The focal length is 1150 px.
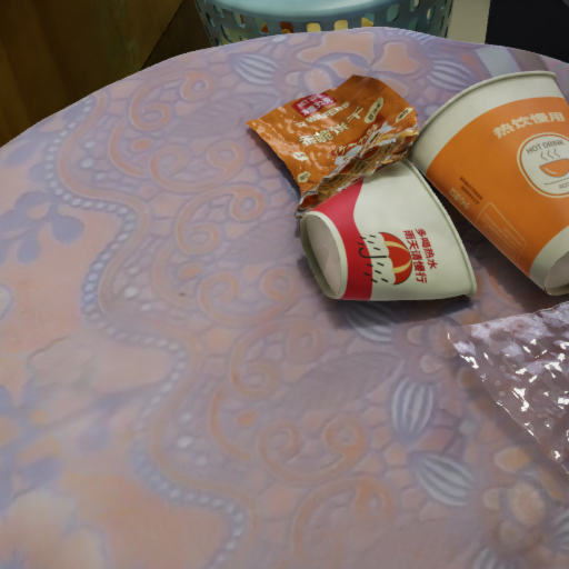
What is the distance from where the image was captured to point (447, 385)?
63.5 centimetres

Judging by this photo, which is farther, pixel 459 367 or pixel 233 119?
pixel 233 119

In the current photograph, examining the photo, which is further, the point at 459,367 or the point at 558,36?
the point at 558,36

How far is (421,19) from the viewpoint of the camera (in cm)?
94.5

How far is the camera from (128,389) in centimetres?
64.3

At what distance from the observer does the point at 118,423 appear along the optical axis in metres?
0.632

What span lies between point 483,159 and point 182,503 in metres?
0.257

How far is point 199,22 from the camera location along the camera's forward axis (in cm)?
125.0

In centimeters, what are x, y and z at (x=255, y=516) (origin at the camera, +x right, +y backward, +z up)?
(-1.5, -60.0, -12.1)

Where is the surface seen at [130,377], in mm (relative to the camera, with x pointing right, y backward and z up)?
(-86, -647, -52)

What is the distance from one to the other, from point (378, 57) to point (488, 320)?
0.702 ft

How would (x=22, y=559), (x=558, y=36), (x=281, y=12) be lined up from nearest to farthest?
(x=22, y=559) → (x=558, y=36) → (x=281, y=12)

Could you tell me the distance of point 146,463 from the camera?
2.029ft

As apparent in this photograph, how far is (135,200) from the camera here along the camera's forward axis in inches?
28.12

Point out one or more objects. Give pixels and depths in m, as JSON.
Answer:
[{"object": "orange snack bag", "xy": [329, 123], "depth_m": 0.734}]

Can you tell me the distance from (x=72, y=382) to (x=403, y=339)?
18.8 cm

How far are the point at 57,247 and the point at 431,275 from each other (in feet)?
0.746

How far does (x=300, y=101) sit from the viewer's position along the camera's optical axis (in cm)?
74.6
